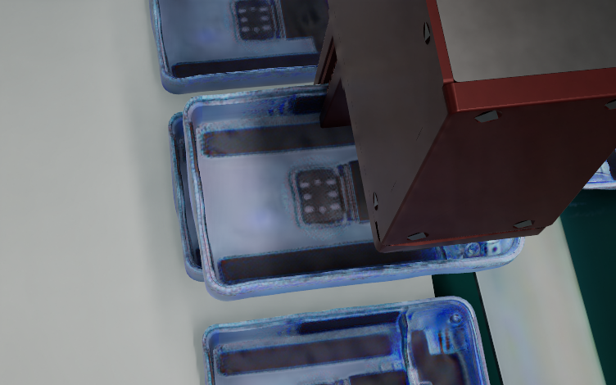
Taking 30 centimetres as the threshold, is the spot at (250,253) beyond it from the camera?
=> Yes.
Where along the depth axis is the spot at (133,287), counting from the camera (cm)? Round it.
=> 50 centimetres.
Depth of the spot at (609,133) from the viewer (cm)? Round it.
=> 28 centimetres.
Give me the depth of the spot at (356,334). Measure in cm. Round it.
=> 50 centimetres.
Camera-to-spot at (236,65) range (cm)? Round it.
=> 54 centimetres.
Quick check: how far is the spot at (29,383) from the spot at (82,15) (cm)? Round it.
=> 15 centimetres.
